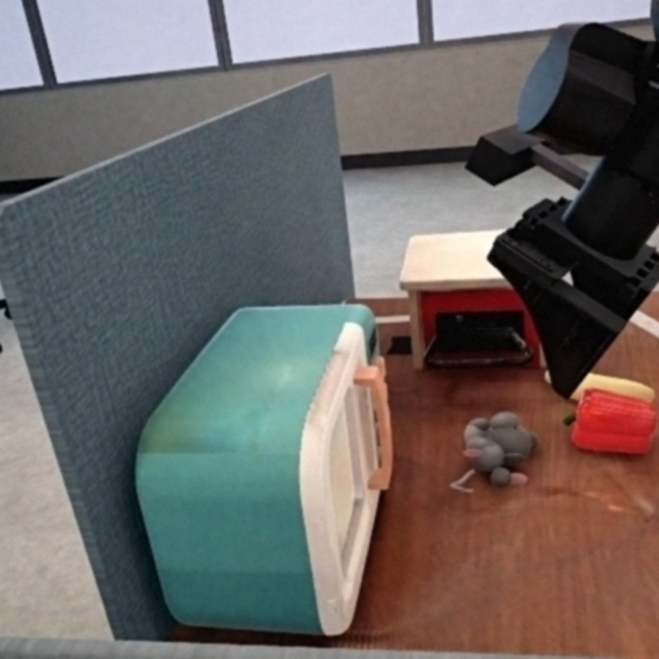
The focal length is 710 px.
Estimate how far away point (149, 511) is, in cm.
39.3
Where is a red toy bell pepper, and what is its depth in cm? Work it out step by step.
Pixel: (628, 421)
Edges: (571, 413), (651, 432)
Size in pixels = sqrt((651 - 571)^2 + (432 - 413)^2) = 82 px
True size: about 6.2 cm
Distance from the camera = focal length * true size / size in pixels = 710 * 6.2 / 82 = 53.7 cm
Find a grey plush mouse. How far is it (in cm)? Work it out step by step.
Pixel: (480, 452)
Edges: (480, 470), (523, 426)
Size in pixels = sqrt((523 - 480)^2 + (470 - 426)^2) = 62 px
True size: about 5.0 cm
Distance from the camera = focal length * true size / size in pixels = 710 * 5.0 / 62 = 57.3 cm
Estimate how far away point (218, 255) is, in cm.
55.0
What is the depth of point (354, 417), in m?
0.479
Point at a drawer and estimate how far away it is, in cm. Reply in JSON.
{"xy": [461, 321], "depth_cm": 70.4}
